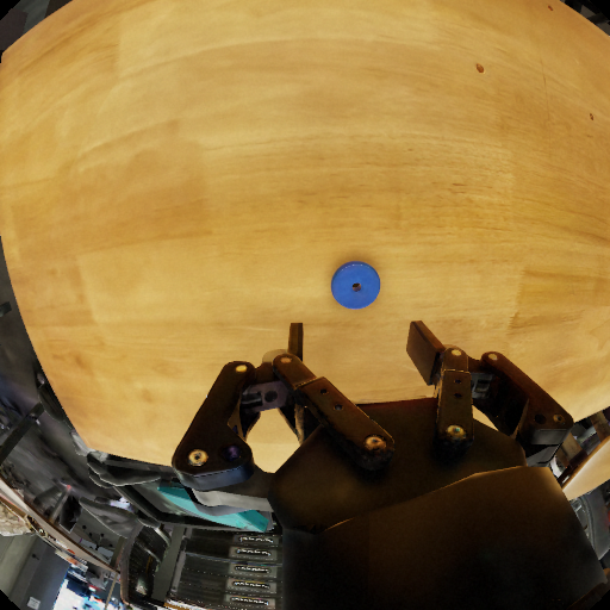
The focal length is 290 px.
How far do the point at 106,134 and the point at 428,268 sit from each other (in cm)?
29.5

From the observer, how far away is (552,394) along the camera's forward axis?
0.28m

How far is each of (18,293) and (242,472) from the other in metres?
0.38

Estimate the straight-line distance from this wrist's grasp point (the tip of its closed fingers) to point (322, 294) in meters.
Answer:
0.06

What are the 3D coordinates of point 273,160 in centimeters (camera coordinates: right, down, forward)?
(-2.3, -10.4, 18.8)

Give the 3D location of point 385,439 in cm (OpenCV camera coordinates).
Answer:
(2.2, 3.7, 7.2)

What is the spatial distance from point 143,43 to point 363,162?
21.6 cm

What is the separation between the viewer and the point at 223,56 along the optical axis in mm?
153

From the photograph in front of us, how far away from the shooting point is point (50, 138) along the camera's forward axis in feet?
0.55

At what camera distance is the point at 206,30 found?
0.14 m

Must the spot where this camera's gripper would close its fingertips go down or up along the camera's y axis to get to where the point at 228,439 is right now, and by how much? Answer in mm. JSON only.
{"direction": "down", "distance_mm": 23}

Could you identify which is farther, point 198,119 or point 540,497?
point 198,119

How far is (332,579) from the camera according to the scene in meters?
0.03

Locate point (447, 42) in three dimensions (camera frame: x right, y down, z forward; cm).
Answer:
(11.4, -21.1, 14.1)

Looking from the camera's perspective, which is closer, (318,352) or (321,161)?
(321,161)

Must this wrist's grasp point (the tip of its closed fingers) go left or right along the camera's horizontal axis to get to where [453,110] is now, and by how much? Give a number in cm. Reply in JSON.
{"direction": "right", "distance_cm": 8.5}

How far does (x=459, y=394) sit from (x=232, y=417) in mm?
79

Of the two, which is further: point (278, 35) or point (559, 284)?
point (559, 284)

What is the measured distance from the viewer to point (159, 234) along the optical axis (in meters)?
0.21

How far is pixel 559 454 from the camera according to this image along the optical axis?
21.59 inches

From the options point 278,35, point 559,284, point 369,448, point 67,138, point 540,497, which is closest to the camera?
point 540,497

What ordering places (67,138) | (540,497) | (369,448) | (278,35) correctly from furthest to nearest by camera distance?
(67,138)
(278,35)
(369,448)
(540,497)

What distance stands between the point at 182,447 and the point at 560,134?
1.170 feet

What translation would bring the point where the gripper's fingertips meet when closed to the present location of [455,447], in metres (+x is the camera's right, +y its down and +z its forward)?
(0.013, 0.024, -0.104)

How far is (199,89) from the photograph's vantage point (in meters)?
0.16

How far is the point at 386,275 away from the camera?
22.1 centimetres

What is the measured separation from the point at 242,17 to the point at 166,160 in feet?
0.44
